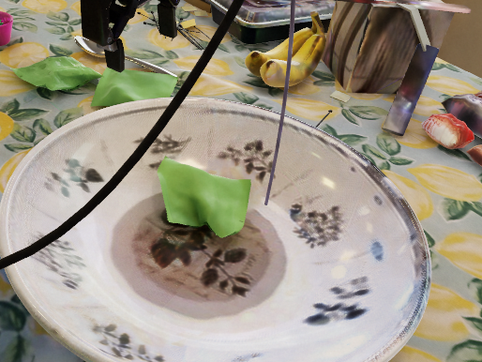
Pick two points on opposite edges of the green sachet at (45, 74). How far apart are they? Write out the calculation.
Physical size ≈ 11.0 cm
Endpoints: (15, 74), (100, 74)
Size in pixels = 100 − 15 = 85 px
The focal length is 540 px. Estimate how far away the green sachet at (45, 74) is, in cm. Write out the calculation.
Depth = focal length × physical size / size in pixels = 540 × 11.0 / 85 = 69.9 cm
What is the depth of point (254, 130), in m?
0.569
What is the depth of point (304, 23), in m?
0.889
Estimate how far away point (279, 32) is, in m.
0.876
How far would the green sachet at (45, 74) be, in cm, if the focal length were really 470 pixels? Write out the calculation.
Depth = focal length × physical size / size in pixels = 470 × 11.0 / 85 = 60.8 cm
